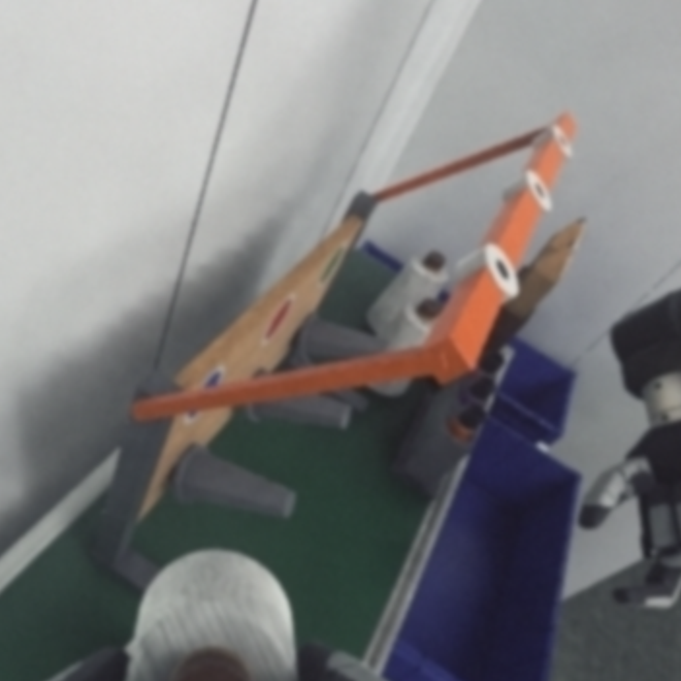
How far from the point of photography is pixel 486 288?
273 millimetres

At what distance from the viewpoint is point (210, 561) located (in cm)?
22.5

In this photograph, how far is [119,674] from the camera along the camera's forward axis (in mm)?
159

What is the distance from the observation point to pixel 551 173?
1.465ft

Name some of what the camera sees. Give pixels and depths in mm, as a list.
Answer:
- pirn block (425,454): 664 mm
- wooden peg board (185,404): 288 mm

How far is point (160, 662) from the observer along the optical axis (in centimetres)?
14.8

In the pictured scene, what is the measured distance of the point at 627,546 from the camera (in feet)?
4.269

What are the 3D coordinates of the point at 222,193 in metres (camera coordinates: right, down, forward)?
(-0.114, -0.119, 0.538)

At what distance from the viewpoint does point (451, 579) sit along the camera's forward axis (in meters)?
0.845

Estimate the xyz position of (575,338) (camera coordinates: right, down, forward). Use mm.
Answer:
(420, 33, 1214)

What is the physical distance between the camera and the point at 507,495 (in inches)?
40.13
